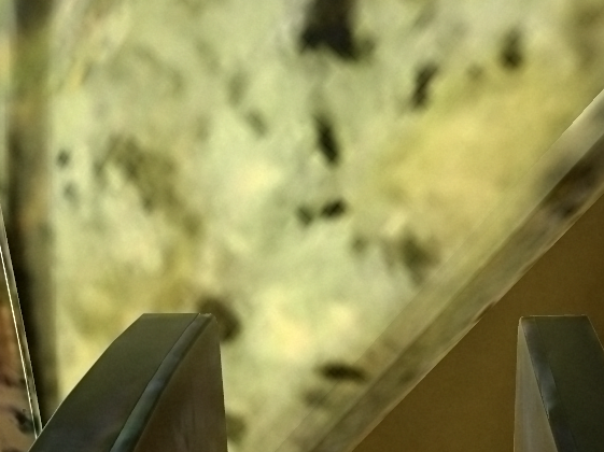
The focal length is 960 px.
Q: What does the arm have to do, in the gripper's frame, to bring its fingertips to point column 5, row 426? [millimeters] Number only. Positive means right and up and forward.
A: -77, -43, 83
